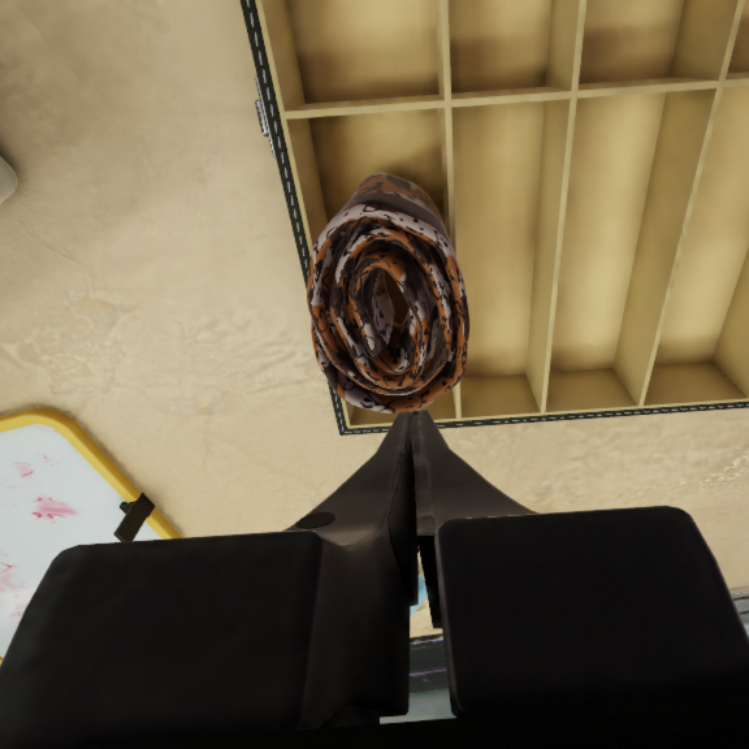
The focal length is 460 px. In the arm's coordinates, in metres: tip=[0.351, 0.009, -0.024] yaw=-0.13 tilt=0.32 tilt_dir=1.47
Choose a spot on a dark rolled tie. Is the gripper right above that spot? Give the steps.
Dark rolled tie: pixel (356, 304)
Spot straight below the gripper: (414, 311)
Error right in the picture: about -0.024 m
Error up in the picture: about 0.006 m
Picture right, in the arm's axes = (cos(yaw), sin(yaw)) = (cos(-0.13), sin(-0.13)) = (0.992, -0.130)
Picture up, in the arm's axes = (-sin(yaw), cos(yaw)) = (0.130, 0.992)
Move = error right * picture right + error up * picture up = -0.024 * (0.992, -0.130) + 0.006 * (0.130, 0.992) = (-0.023, 0.009) m
Goal = tip + move = (0.351, 0.009) + (-0.023, 0.009) = (0.328, 0.018) m
Length of the move = sqrt((-0.023)^2 + 0.009^2) = 0.025 m
Lined up (within 0.02 m)? 0.025 >= 0.02, so no
